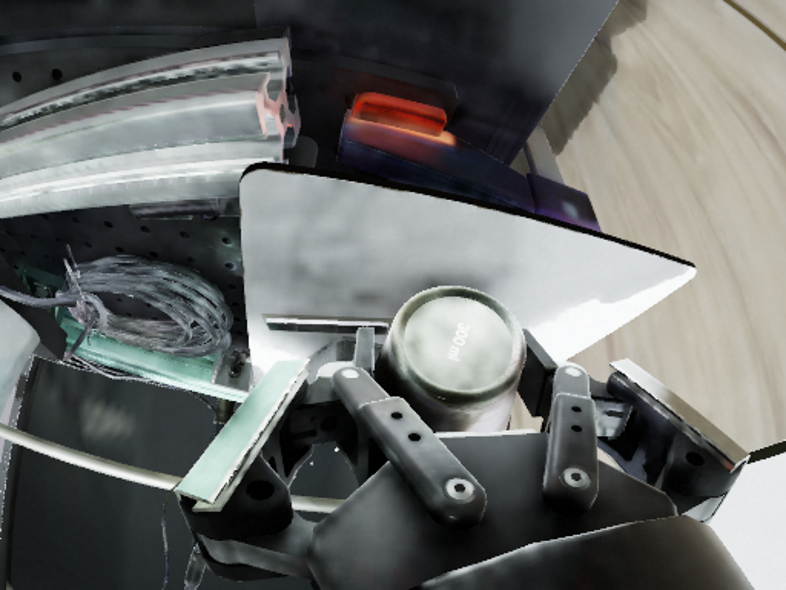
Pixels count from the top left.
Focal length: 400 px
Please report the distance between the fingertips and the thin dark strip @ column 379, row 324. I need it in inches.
~1.2 in

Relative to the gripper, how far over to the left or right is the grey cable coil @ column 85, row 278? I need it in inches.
8.7 in to the left

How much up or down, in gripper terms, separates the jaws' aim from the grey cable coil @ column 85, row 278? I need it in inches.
0.7 in up

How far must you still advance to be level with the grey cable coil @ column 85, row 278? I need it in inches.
~2.0 in

